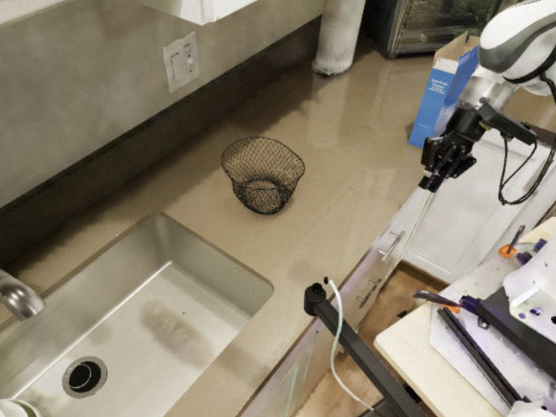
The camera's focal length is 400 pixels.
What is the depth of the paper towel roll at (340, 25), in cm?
129.5
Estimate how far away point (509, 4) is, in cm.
132.8
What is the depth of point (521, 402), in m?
0.516
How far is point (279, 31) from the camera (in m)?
1.277
